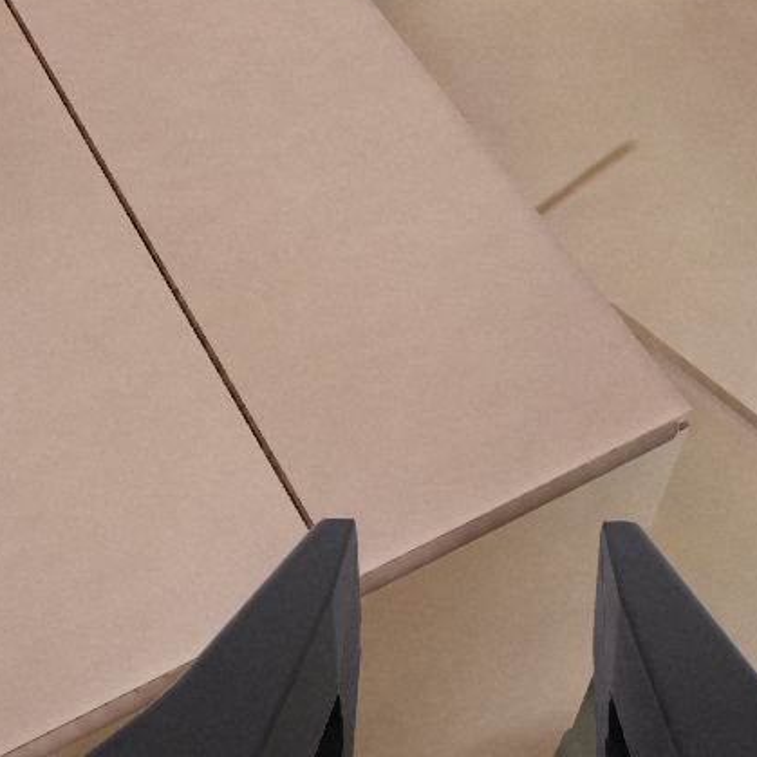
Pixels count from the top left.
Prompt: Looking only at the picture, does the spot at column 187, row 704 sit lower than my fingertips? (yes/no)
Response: Yes.

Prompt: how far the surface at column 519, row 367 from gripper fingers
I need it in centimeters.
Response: Around 11 centimeters to the surface at column 519, row 367.

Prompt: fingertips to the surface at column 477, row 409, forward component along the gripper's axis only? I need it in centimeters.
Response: I'd say 9 centimeters.

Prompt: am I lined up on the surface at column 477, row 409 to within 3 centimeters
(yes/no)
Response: no

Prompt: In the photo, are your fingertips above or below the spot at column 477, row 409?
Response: The fingertips appear below the spot at column 477, row 409 in the photo.

